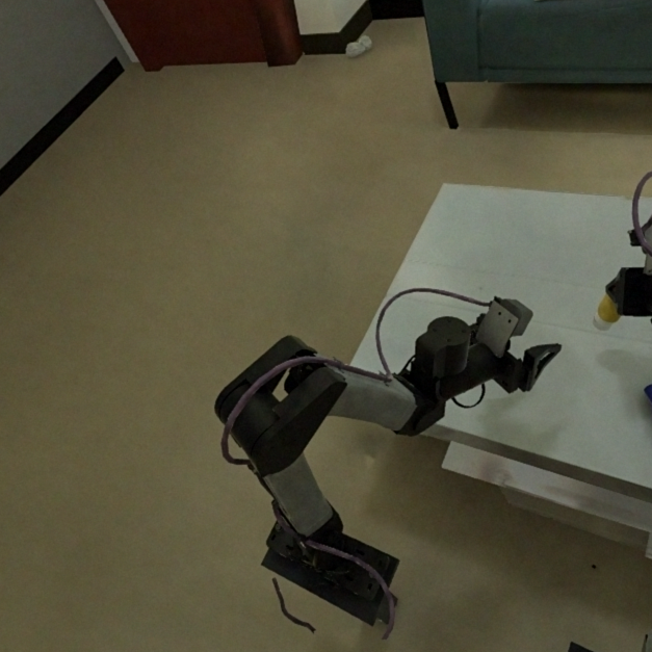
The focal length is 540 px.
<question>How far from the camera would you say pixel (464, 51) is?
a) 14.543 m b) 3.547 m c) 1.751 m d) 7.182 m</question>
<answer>c</answer>
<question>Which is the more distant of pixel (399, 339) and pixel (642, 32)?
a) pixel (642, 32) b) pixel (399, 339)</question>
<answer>a</answer>
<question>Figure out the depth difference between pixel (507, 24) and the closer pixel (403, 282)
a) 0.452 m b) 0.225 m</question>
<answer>a</answer>
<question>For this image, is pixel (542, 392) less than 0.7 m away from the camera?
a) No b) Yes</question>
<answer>a</answer>
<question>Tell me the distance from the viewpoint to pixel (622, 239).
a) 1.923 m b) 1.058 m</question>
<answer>b</answer>
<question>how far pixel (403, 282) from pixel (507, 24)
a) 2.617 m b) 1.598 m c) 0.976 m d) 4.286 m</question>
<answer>c</answer>
